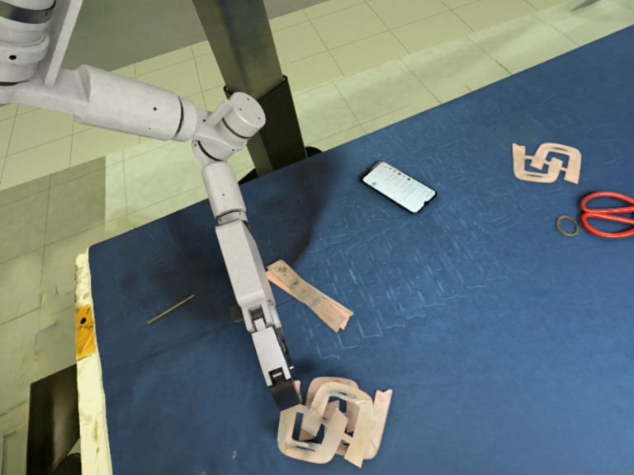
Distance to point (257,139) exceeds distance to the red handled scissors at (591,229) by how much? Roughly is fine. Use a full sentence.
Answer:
The extra depth of point (257,139) over the red handled scissors at (591,229) is 47 cm.
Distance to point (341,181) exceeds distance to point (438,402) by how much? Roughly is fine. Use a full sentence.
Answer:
The extra depth of point (341,181) over point (438,402) is 28 cm.
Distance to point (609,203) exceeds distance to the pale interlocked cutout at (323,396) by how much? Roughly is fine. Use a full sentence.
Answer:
The extra depth of point (609,203) over the pale interlocked cutout at (323,396) is 17 cm.
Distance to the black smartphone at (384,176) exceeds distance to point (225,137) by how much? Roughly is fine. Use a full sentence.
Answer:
The extra depth of the black smartphone at (384,176) over point (225,137) is 23 cm.
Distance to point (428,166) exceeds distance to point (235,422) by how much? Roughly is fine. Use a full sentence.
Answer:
The extra depth of point (428,166) over point (235,422) is 24 cm.
